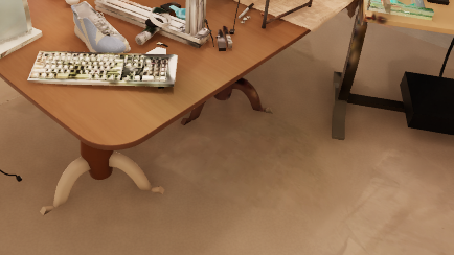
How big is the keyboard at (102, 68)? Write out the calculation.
Real size: about 44.1 cm
Edges: (33, 66), (175, 71)
Size in pixels = sqrt((175 - 33)^2 + (71 - 66)^2) = 142 px
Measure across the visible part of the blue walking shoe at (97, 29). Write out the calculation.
Real size: about 11.2 cm
Edges: (84, 42), (107, 21)
Size in pixels = sqrt((107 - 84)^2 + (42 - 21)^2) = 31 px
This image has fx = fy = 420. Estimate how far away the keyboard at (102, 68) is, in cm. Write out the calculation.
Distance from the camera = focal length * real size / size in pixels = 420 * 44.1 / 142 = 130.4 cm
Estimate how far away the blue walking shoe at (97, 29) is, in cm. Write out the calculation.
Distance from the camera = focal length * real size / size in pixels = 420 * 11.2 / 31 = 151.7 cm
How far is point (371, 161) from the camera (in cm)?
224.3
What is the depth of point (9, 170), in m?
1.992
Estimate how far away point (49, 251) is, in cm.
171.3
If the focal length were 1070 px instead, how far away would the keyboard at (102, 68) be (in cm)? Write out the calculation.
Distance from the camera = focal length * real size / size in pixels = 1070 * 44.1 / 142 = 332.3 cm
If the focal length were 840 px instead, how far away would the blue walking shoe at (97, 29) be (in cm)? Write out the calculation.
Distance from the camera = focal length * real size / size in pixels = 840 * 11.2 / 31 = 303.5 cm
